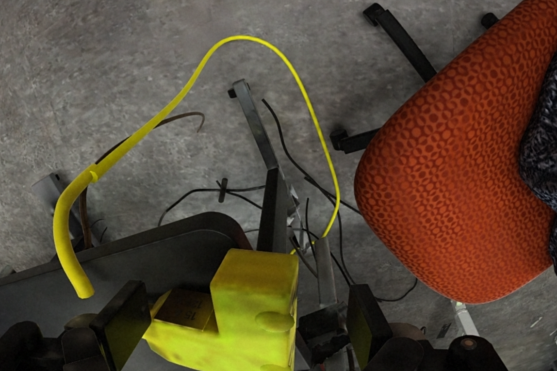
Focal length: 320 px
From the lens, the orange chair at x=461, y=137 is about thirty-seven centimetres away.
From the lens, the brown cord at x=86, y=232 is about twenty centimetres away.
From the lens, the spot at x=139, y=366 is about twenty-two centimetres away.
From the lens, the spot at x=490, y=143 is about thirty-nine centimetres away.
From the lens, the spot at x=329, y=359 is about twenty-five centimetres away.
